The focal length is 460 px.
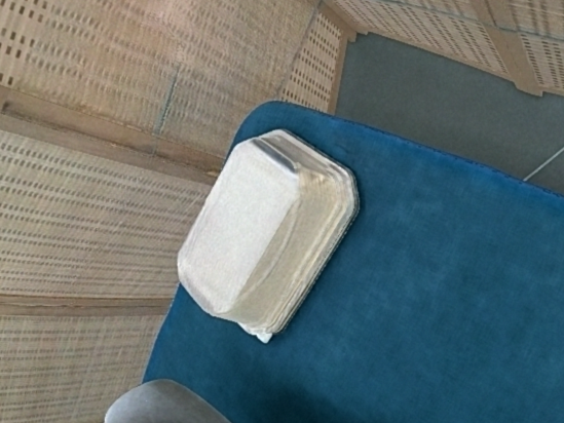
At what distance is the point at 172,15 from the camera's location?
762 millimetres

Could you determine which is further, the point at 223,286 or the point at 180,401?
the point at 223,286

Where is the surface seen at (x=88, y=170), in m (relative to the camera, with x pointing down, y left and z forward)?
(-0.064, 0.328, 0.730)

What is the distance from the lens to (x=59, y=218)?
77.8 cm

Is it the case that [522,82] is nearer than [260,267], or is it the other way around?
[260,267]

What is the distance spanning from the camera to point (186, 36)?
0.799 metres

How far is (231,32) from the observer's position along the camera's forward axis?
0.892 metres

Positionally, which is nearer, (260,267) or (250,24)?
(260,267)

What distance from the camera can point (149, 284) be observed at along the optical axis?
1.143 m

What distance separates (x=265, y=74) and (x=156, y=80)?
0.311 m

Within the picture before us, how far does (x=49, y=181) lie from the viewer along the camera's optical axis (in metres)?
0.698

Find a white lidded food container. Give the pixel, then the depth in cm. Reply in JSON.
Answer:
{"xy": [288, 239], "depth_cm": 38.0}

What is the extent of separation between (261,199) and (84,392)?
111.4 centimetres

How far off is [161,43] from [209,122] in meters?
0.189

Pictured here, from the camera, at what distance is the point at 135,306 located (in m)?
1.187

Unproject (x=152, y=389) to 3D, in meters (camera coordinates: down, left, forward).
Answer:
(0.138, 0.099, 0.327)

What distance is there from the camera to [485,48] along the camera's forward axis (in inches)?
34.57

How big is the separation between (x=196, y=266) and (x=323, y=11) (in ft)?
3.100
